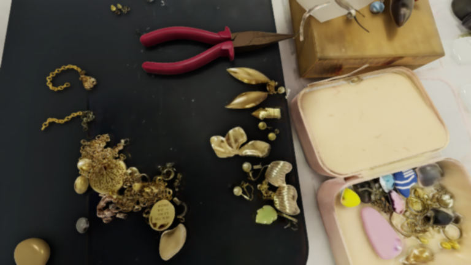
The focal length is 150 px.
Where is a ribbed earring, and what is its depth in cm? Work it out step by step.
Pixel: (289, 206)
Edges: (274, 202), (296, 198)
Span in the image = √((296 − 274)² + (202 − 198)²) = 22 px
Real span ≈ 2.1 cm
Distance = focal length × real span ÷ span in the image = 150 × 2.1 ÷ 22 = 14.3 cm
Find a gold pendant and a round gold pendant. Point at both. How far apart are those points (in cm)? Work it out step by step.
Gold pendant: at (171, 243), depth ≈ 12.4 cm
Round gold pendant: at (103, 175), depth ≈ 13.4 cm
Gap across the image ≈ 8.6 cm
Depth gap = 13.4 − 12.4 = 1.0 cm
Distance = √(gap across the image² + depth gap²) = √(8.6² + 1.0²) = 8.7 cm
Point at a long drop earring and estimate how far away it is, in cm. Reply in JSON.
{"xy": [259, 97], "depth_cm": 15.1}
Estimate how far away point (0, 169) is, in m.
0.133
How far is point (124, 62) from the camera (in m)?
0.156
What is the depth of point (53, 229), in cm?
12.8
